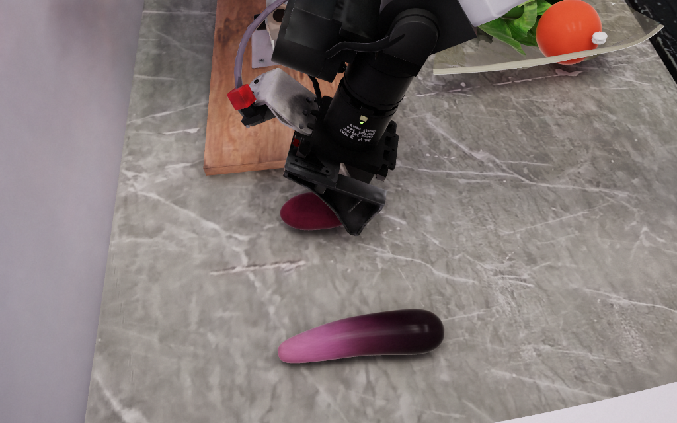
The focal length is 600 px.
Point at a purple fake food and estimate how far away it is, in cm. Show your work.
Location: (384, 331)
Endpoints: (283, 341), (444, 329)
Apparent span = √((444 - 283)² + (341 - 329)²) = 161 px
Actual span ≈ 15.3 cm
Distance from the camera = focal length · actual span / apparent span = 600 · 15.3 / 161 = 57.0 cm
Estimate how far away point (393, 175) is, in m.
0.71
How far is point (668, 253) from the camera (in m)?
0.62
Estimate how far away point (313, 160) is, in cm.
56.7
